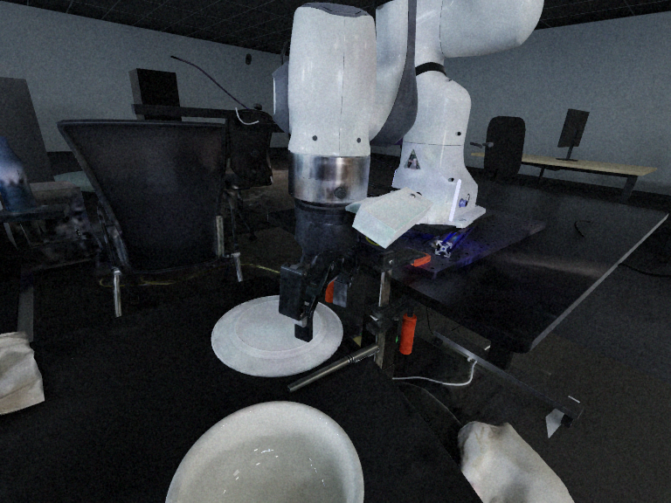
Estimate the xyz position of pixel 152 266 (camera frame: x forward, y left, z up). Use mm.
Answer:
(1342, 767, -64)

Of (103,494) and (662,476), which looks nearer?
(103,494)

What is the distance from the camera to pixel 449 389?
132.8 centimetres

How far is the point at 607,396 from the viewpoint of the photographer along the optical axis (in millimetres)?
1331

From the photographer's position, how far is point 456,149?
1.832 feet

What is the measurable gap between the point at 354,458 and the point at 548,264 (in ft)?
1.626

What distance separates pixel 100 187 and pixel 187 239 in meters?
0.354

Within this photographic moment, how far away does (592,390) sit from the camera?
135.8 centimetres

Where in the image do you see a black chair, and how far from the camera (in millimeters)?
(151,230), 1277 millimeters

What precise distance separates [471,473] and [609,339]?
1363 millimetres

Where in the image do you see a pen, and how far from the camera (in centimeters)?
[342, 361], 40.8 centimeters

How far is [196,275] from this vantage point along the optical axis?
212.1 cm

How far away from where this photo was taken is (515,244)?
2.094 ft

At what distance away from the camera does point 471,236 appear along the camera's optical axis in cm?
63.7

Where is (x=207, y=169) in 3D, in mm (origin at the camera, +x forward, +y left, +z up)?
(1273, 509, 325)

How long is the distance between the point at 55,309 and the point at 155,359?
5.969 feet

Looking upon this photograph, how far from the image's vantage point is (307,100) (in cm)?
29.2

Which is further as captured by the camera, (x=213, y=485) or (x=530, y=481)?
(x=530, y=481)
